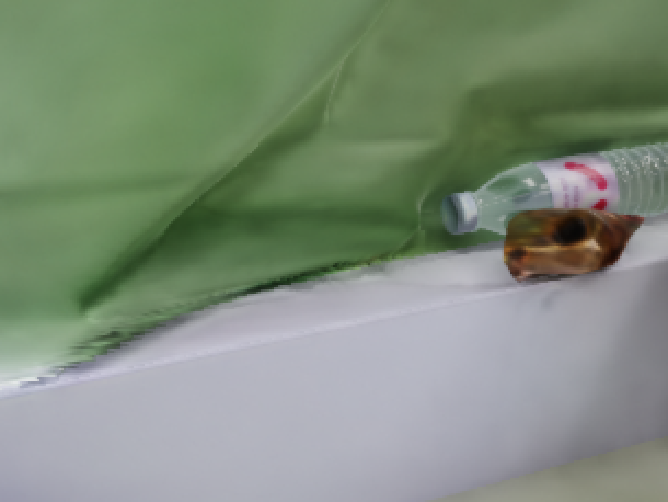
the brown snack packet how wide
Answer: That'd be about 48 mm.
